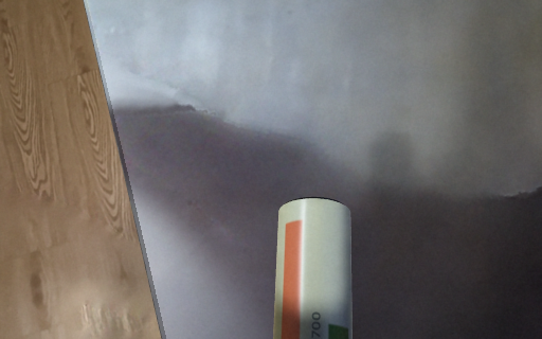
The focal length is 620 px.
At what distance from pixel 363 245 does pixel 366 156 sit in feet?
0.111

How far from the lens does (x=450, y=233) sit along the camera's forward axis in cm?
20.6

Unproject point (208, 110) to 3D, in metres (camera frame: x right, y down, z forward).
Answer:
(-0.024, -0.023, 0.236)

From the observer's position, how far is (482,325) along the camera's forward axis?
191 mm

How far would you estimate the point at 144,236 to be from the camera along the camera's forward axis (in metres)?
0.215

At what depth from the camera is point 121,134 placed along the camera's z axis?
0.770ft

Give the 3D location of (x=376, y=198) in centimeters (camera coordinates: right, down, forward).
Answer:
(3.7, 1.0, 21.4)

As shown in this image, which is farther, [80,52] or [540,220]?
[80,52]

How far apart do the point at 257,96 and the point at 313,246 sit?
0.437 ft

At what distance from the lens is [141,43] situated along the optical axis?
0.253m

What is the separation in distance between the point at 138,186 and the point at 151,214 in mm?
13

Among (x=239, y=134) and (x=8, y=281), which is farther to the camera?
(x=8, y=281)

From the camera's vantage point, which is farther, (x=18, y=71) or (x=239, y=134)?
(x=18, y=71)

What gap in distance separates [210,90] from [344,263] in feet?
0.465

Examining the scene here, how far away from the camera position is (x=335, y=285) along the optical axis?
108mm

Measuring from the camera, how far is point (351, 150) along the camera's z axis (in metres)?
0.223

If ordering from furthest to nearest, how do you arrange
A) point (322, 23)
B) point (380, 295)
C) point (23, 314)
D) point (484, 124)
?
point (23, 314) → point (322, 23) → point (484, 124) → point (380, 295)

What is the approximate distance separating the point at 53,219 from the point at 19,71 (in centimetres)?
39.8

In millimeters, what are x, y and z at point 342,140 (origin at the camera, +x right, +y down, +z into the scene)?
(26, -11, 225)

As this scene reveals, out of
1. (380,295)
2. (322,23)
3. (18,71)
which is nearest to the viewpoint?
(380,295)

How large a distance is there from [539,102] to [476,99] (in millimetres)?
22

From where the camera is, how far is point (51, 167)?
129.4 centimetres

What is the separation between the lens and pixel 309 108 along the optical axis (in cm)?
23.2
